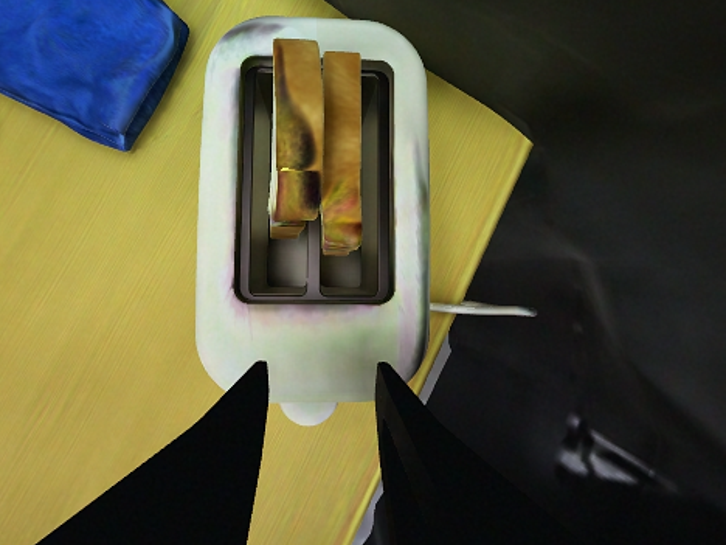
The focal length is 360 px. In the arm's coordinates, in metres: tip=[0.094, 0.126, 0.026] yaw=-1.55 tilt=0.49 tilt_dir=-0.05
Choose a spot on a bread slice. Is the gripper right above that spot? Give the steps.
Bread slice: at (298, 204)
Where the gripper would land: (319, 328)
Gap right in the picture ≈ -0.010 m
Gap up in the picture ≈ 0.060 m
Picture right, in the arm's axes = (cos(yaw), sin(yaw)) = (cos(-1.55), sin(-1.55)) = (0.021, -1.000)
Picture up, in the arm's axes = (-sin(yaw), cos(yaw)) = (1.000, 0.021)
Move = gap right × picture right + gap up × picture up = -0.010 × (0.021, -1.000) + 0.060 × (1.000, 0.021) = (0.060, 0.011) m
New position = tip + move = (0.094, 0.126) + (0.060, 0.011) = (0.154, 0.137) m
Distance to move = √(0.060² + 0.011²) = 0.061 m
Lined up (within 0.02 m)? 0.061 ≥ 0.02, so no
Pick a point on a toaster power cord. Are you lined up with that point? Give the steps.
Toaster power cord: at (438, 308)
Where the gripper would land: (319, 328)
Gap right in the picture ≈ 0.119 m
Gap up in the picture ≈ -0.005 m (as if seen from straight overhead; perspective puts the point's pixel above the landing spot)
Picture right, in the arm's axes = (cos(yaw), sin(yaw)) = (cos(-1.55), sin(-1.55)) = (0.021, -1.000)
Picture up, in the arm's axes = (-sin(yaw), cos(yaw)) = (1.000, 0.021)
Move = gap right × picture right + gap up × picture up = 0.119 × (0.021, -1.000) + (-0.005) × (1.000, 0.021) = (-0.003, -0.119) m
New position = tip + move = (0.094, 0.126) + (-0.003, -0.119) = (0.091, 0.007) m
Distance to move = √((-0.003)² + (-0.119)²) = 0.119 m
Lined up (within 0.02 m)? 0.119 ≥ 0.02, so no
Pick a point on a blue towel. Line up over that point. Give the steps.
Blue towel: at (27, 36)
Where the gripper would land: (319, 328)
Gap right in the picture ≈ -0.264 m
Gap up in the picture ≈ 0.238 m
Picture right, in the arm's axes = (cos(yaw), sin(yaw)) = (cos(-1.55), sin(-1.55)) = (0.021, -1.000)
Picture up, in the arm's axes = (-sin(yaw), cos(yaw)) = (1.000, 0.021)
Move = gap right × picture right + gap up × picture up = -0.264 × (0.021, -1.000) + 0.238 × (1.000, 0.021) = (0.232, 0.269) m
New position = tip + move = (0.094, 0.126) + (0.232, 0.269) = (0.326, 0.395) m
Distance to move = √(0.232² + 0.269²) = 0.355 m
Lined up before moving (within 0.02 m)? 0.355 ≥ 0.02, so no
